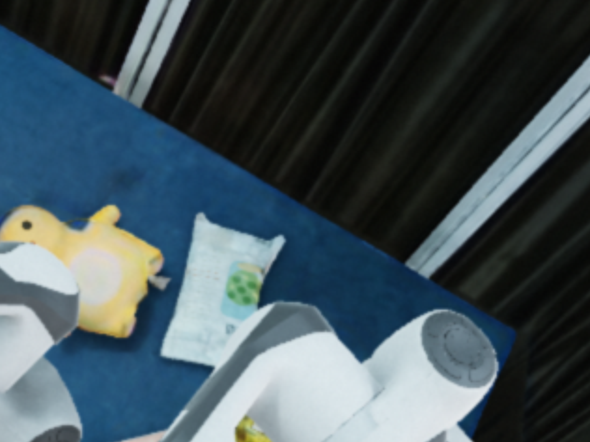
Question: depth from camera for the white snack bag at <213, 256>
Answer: About 1.90 m.

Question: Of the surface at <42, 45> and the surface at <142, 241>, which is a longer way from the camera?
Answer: The surface at <42, 45>.

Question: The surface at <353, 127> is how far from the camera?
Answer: I'd say 2.09 m.

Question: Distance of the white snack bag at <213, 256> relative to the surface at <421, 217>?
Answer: It's about 0.40 m.

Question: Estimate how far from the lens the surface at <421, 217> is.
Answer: I'd estimate 2.19 m.

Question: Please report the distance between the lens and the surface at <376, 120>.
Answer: The depth is 2.06 m.

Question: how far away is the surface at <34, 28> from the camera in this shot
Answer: The depth is 2.17 m.

